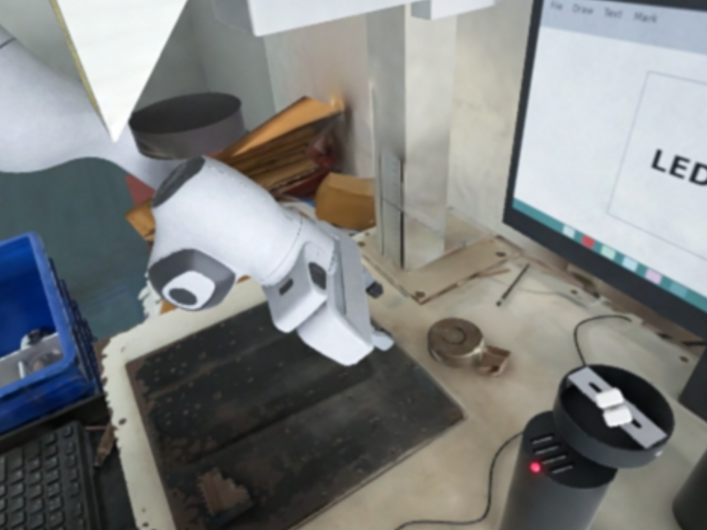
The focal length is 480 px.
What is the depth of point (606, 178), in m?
0.477
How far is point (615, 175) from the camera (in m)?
0.467
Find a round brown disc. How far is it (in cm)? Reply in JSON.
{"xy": [463, 334], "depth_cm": 61.1}
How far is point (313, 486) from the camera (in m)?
0.485
